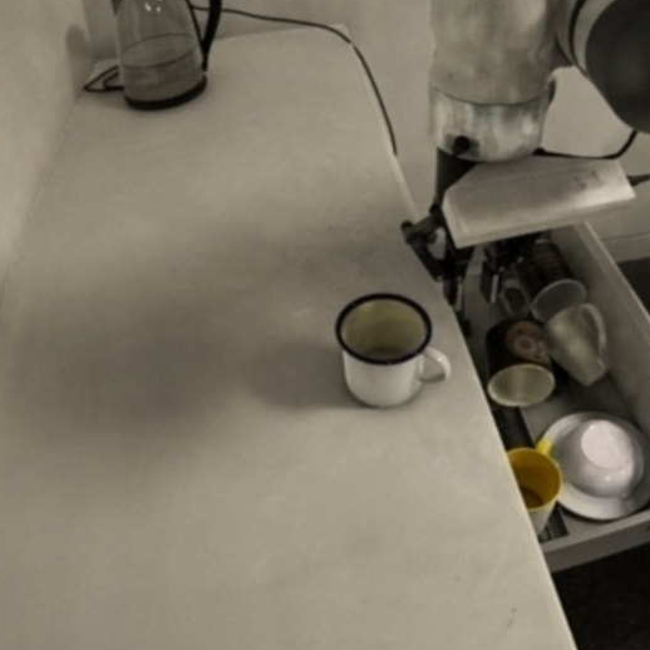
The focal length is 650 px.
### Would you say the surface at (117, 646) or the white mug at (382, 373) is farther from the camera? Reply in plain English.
The farther one is the white mug at (382, 373).

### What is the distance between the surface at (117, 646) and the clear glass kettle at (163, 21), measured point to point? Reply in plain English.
roughly 963 millimeters

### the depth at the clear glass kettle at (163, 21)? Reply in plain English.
That's 1029 millimeters.

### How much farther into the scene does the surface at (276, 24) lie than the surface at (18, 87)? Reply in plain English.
Depth difference is 435 millimeters.

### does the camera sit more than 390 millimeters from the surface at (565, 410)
Yes.

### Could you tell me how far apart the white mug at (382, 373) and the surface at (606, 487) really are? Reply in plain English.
I get 350 millimeters.

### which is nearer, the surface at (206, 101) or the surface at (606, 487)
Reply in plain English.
I'd say the surface at (606, 487).

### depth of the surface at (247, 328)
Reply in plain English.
749 millimeters, roughly.

